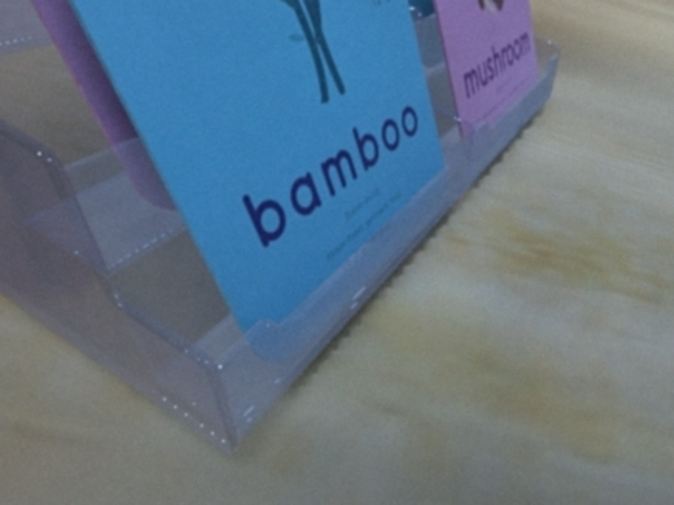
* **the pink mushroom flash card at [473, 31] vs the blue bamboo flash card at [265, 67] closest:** the blue bamboo flash card
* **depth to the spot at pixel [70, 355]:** 4 inches
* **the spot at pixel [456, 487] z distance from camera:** 4 inches
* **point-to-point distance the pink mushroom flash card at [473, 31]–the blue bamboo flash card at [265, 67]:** 4 inches
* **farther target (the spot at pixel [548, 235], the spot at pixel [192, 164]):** the spot at pixel [548, 235]
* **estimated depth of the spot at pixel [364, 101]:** 4 inches
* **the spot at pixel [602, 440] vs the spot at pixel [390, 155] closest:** the spot at pixel [602, 440]
